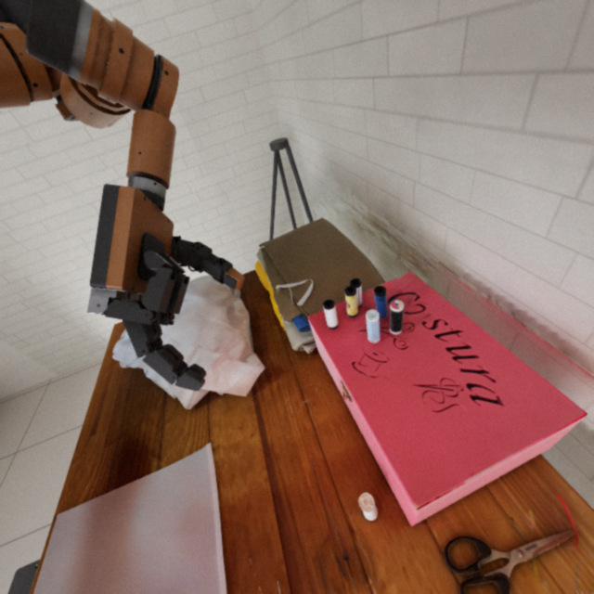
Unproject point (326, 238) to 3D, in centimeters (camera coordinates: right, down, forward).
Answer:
(8.3, -16.7, 76.2)

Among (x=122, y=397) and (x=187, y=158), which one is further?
(x=187, y=158)

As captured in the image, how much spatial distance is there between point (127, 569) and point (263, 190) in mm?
1508

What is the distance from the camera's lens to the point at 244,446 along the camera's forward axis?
453 millimetres

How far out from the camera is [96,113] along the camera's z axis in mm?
406

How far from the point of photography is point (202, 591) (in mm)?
336

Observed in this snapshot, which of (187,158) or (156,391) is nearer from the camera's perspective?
(156,391)

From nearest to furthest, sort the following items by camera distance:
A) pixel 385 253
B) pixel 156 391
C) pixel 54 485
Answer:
pixel 156 391 → pixel 385 253 → pixel 54 485

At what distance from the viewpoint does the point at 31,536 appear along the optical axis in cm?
114.8

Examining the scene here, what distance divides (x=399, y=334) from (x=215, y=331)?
348 millimetres

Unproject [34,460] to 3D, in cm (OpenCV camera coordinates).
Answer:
(-137.5, 85.9, 141.2)

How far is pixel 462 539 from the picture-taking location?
31.6 cm

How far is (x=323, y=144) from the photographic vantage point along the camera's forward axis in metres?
0.917

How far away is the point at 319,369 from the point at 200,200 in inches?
50.09

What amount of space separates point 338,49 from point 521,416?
0.782 meters

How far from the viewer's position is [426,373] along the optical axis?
0.360m

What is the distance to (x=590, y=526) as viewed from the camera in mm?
300
